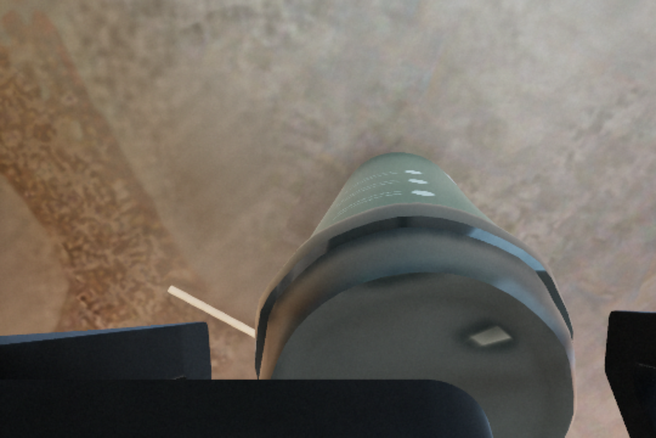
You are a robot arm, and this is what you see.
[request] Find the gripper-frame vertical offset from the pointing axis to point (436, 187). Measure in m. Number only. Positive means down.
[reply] -0.023
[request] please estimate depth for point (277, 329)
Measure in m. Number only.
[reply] 0.136
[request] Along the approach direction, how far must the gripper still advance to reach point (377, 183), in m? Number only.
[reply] 0.075
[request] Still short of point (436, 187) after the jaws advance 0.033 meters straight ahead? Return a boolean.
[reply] True
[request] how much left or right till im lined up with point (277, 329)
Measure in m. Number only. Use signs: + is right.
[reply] -0.029
